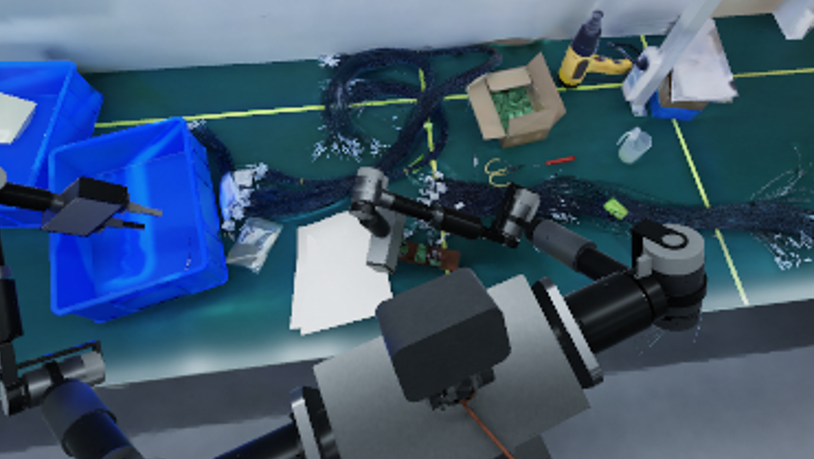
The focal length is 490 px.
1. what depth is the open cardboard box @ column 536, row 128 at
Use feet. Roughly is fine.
4 ft
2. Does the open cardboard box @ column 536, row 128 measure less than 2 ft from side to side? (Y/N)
Y
